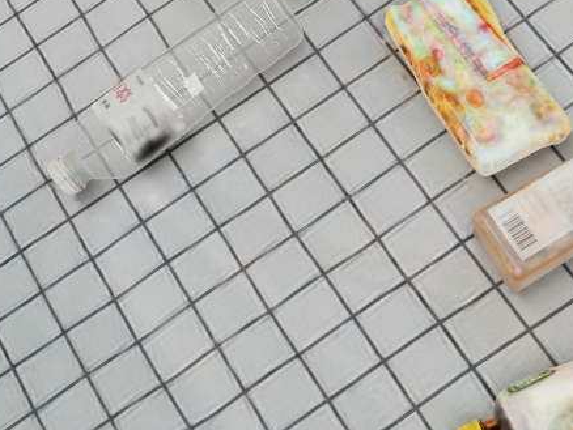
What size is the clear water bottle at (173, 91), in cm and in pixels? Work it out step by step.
Physical span ~ 20.8 cm
Edge pixels: (67, 175), (287, 3)
Apparent span = sqrt((287 - 67)**2 + (175 - 3)**2) = 279 px
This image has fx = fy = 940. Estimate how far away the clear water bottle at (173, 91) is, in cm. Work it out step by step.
Depth = focal length * physical span / apparent span = 940 * 20.8 / 279 = 70.1 cm
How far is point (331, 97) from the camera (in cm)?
73.3
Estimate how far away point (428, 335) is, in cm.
66.4
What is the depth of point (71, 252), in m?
0.736
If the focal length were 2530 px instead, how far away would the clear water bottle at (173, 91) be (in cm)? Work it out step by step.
Depth = focal length * physical span / apparent span = 2530 * 20.8 / 279 = 188.6 cm
